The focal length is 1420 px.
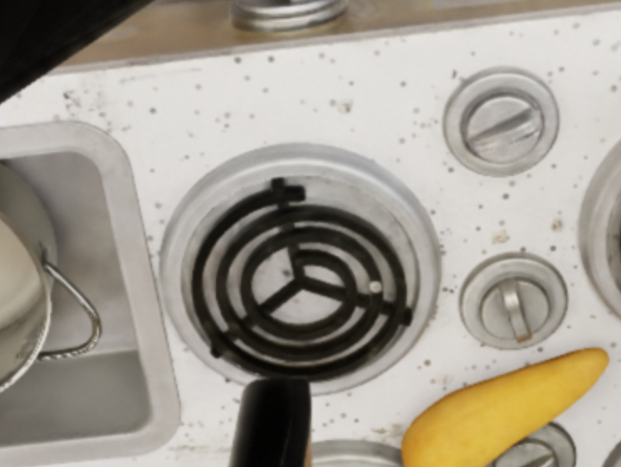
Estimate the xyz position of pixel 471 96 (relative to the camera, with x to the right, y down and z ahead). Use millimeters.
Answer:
(73, -62, 639)

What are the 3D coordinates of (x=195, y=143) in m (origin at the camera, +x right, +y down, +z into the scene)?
(-0.053, -0.042, 0.657)

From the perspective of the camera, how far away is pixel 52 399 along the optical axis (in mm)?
759

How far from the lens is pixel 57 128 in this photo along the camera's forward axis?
2.137 feet

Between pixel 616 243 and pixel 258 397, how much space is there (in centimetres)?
54.5

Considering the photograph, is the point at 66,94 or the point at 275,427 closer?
the point at 275,427

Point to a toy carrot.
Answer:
[432, 456]

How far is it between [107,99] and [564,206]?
0.219m

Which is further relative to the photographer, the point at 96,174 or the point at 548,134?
the point at 96,174

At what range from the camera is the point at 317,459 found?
72.6 centimetres

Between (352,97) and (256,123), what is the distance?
0.149 ft

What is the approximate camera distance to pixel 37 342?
710 millimetres

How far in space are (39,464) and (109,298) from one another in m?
0.095

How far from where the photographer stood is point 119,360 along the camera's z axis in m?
0.779

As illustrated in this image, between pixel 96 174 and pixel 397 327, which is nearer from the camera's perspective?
pixel 397 327

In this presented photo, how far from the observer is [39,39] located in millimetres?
62

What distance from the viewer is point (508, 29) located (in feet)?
2.070

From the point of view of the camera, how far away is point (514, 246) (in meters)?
0.681
